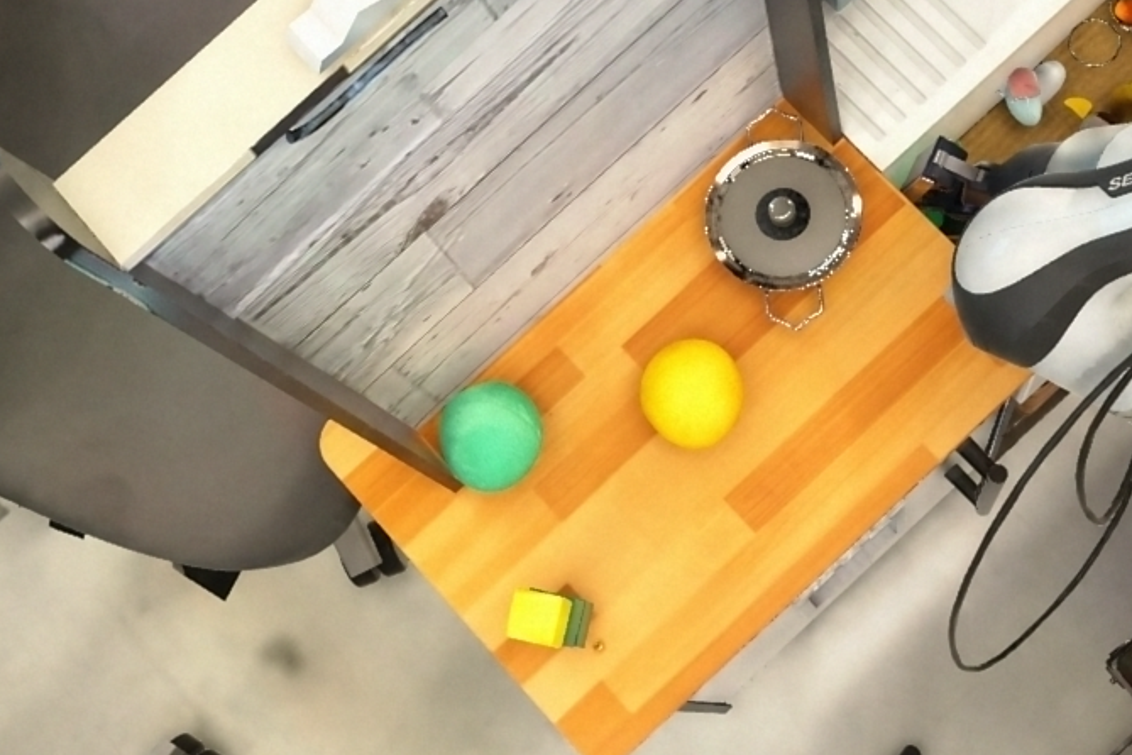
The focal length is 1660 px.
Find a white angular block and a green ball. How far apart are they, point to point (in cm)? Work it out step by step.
White angular block: at (352, 2), depth ≈ 62.6 cm
Green ball: at (489, 449), depth ≈ 102.7 cm
Difference in the image plane ≈ 18.4 cm
Depth difference = 102.7 - 62.6 = 40.1 cm
Straight-line distance = sqrt(difference in the image plane^2 + depth difference^2) = sqrt(18.4^2 + 40.1^2) = 44.1 cm
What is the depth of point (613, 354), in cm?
109.1
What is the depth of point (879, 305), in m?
1.076
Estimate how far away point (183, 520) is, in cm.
121.1
